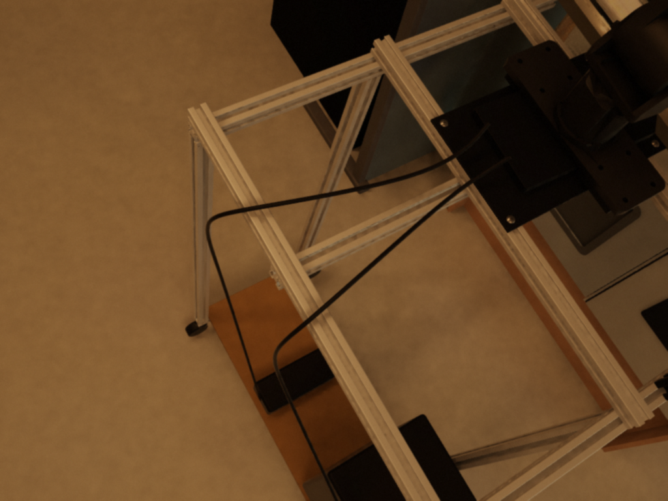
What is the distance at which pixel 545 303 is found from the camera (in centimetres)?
64.2

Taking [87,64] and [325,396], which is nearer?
[325,396]

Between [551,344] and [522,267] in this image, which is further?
[551,344]

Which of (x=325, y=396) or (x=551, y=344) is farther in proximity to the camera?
(x=551, y=344)

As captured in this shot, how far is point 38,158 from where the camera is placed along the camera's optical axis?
4.574ft

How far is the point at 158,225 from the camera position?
1386 millimetres

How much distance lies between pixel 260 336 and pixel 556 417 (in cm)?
64.4

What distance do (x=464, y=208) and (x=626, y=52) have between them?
949mm

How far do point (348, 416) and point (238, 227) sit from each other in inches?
18.27

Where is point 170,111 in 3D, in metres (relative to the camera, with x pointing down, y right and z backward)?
(-0.313, -0.367, -1.494)

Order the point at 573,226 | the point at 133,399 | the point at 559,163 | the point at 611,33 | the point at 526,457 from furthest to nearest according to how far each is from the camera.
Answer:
the point at 526,457, the point at 133,399, the point at 573,226, the point at 559,163, the point at 611,33

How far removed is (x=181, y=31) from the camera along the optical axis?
1581mm

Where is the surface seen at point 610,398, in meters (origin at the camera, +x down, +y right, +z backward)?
(0.137, 0.256, -0.616)

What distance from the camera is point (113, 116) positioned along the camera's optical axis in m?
1.463

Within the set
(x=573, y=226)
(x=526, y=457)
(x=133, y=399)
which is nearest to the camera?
(x=573, y=226)

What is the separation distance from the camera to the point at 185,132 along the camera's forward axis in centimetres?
148.1

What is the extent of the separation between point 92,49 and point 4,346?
69.9 centimetres

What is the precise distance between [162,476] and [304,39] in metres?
0.968

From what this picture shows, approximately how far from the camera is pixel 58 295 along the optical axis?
4.246 feet

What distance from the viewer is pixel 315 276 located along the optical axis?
4.616ft

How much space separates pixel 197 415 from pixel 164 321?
0.197 metres

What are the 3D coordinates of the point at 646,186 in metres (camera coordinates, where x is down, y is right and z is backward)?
(-0.064, 0.313, -0.666)

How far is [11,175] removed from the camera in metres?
1.369
